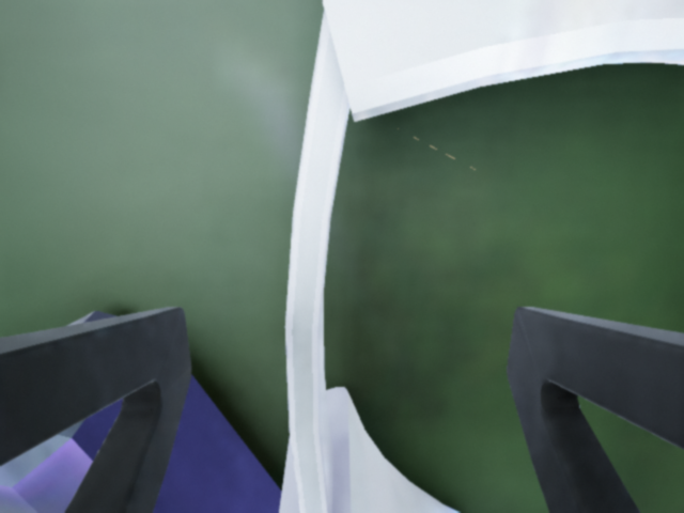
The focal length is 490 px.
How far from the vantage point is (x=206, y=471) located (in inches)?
6.16

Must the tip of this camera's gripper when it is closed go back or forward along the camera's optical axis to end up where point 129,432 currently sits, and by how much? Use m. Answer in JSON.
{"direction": "back", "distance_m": 0.017}

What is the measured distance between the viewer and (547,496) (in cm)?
7.4

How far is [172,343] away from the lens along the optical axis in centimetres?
8.1

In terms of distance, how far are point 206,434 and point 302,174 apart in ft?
0.355

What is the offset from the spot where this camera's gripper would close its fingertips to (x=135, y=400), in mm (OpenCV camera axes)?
(-33, 7, -14)

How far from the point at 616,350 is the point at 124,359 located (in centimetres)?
6.0

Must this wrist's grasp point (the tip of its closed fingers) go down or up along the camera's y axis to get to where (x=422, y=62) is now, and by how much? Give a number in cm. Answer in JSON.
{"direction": "up", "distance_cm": 4.8}

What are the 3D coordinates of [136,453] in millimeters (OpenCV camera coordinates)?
(-29, 28, 70)

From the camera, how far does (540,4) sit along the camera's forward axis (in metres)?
0.079

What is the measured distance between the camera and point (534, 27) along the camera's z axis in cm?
8.1

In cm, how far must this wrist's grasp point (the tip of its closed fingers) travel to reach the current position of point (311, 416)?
4.0

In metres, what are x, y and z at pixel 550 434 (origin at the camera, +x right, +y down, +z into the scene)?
(0.031, 0.026, 0.073)

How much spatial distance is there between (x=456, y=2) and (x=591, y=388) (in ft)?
0.201

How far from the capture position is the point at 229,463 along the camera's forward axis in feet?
0.559

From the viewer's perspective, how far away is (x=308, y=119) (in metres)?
0.096

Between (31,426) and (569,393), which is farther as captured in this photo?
(569,393)

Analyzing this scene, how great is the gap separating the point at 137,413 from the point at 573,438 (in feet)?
0.213

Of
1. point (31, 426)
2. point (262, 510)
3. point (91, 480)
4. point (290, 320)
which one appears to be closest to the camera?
point (31, 426)

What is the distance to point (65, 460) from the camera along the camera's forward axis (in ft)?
0.375

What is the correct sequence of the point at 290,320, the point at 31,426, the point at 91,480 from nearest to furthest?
1. the point at 31,426
2. the point at 91,480
3. the point at 290,320

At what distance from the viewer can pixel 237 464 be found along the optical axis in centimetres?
17.5

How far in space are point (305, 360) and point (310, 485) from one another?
3.8cm

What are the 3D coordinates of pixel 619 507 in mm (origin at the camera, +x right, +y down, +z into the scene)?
(36, 33, 65)

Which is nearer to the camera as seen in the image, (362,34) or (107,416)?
(362,34)

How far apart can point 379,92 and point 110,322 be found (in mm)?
56

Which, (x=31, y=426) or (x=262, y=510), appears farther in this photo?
(x=262, y=510)
